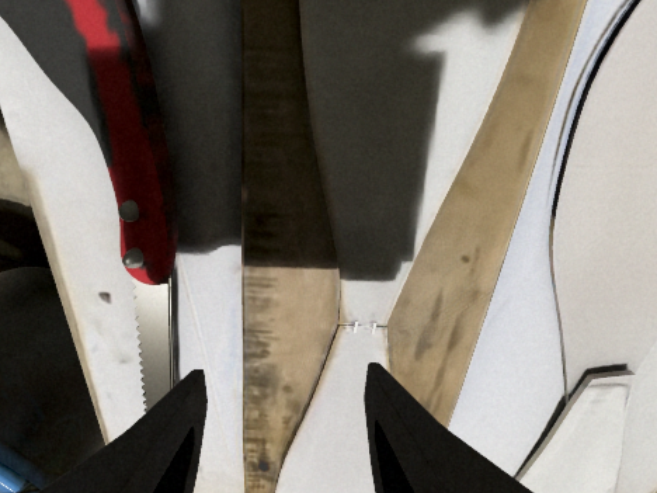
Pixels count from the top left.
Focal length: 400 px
Next, the distance between the hand saw at (108, 44) and pixel (200, 360).
Answer: Around 138 mm
At what distance from the camera does pixel (239, 365) appear?
Answer: Around 193 mm
Could you estimate how far the wooden plank at (305, 263) is from the camera?
Answer: Around 158 mm
Judge whether the hand saw at (108, 44) lies more than 200 mm away from the camera.
Answer: Nope
Estimate how far from the lens pixel (322, 229) is.
Answer: Around 152 mm
Depth of pixel (587, 191) from the viewer?
Answer: Around 160 mm
Please compute the straight-line distance between the wooden plank at (305, 263) and pixel (587, 191).
Answer: Around 108 mm
Has pixel (131, 326) got more than 100 mm of space between it and the camera?
Answer: Yep
